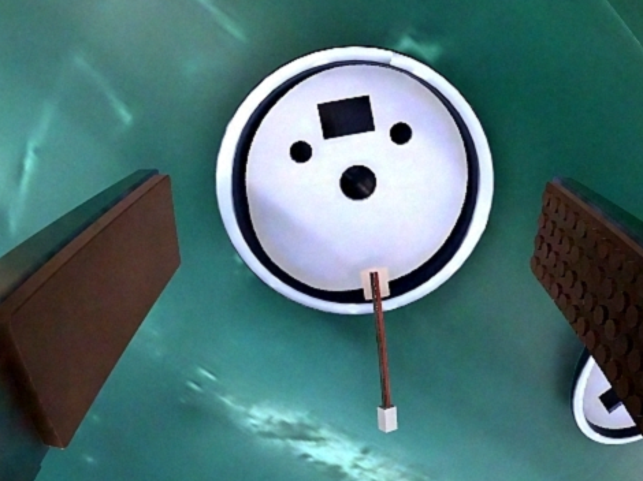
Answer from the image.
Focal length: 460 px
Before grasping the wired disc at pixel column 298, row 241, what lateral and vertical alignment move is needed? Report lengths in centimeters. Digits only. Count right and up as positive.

[-1.4, -1.3]

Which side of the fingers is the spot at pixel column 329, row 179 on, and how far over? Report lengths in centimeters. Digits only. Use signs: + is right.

-0.6

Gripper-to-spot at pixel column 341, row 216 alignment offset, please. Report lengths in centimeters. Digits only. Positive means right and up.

[-0.3, -0.6]

